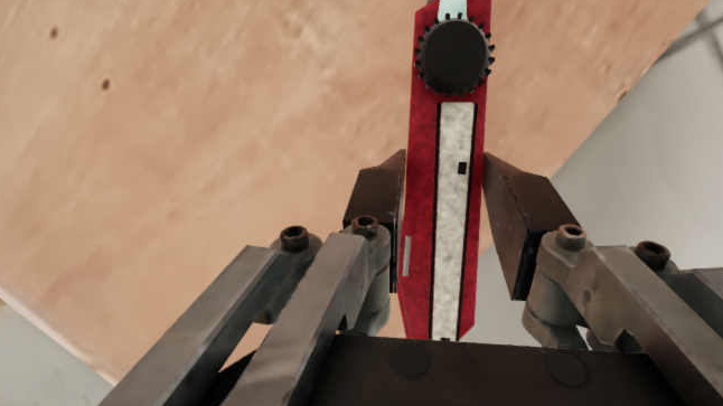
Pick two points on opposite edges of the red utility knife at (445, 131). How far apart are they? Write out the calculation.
Physical span: about 2.6 cm
Endpoints: (408, 129), (484, 134)
Span in pixels = sqrt((484 - 408)^2 + (134 - 129)^2) = 76 px
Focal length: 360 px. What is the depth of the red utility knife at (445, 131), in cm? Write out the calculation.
Distance from the camera = focal length * physical span / span in pixels = 360 * 2.6 / 76 = 12.3 cm
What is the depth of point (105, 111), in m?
0.203
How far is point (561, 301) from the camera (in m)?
0.070
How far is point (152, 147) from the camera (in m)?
0.205
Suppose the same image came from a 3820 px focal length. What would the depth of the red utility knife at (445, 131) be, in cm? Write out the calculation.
Distance from the camera = focal length * physical span / span in pixels = 3820 * 2.6 / 76 = 130.7 cm
